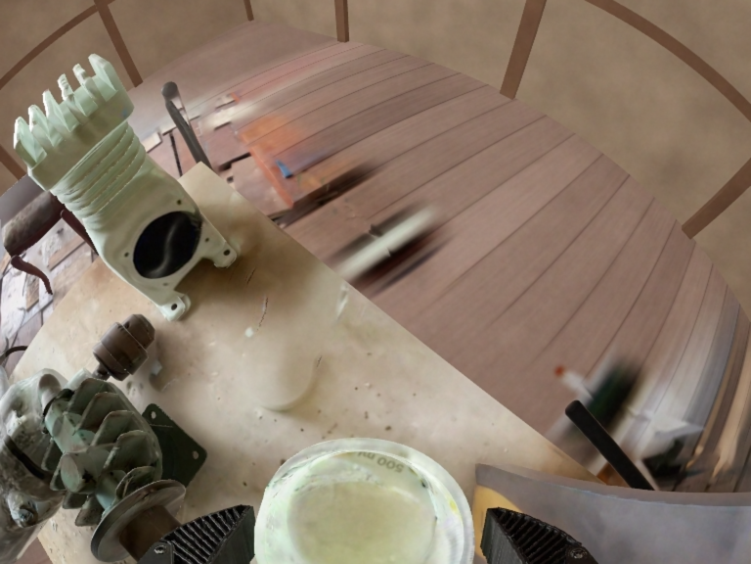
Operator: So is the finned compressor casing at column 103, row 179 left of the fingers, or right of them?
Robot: Left
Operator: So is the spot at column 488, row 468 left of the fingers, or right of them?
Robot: Right
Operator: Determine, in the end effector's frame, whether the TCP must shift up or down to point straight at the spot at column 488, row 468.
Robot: Down
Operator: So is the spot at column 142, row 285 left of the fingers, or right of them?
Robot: Left
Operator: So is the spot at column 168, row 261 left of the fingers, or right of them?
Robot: Left
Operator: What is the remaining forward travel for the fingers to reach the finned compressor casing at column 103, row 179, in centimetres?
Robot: 3.3 centimetres
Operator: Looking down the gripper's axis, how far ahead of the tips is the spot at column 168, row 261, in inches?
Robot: 5.1 inches
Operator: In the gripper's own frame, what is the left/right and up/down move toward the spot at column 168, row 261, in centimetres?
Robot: Left: 20.1 centimetres; up: 14.6 centimetres
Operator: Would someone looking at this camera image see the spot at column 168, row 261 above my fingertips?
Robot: Yes
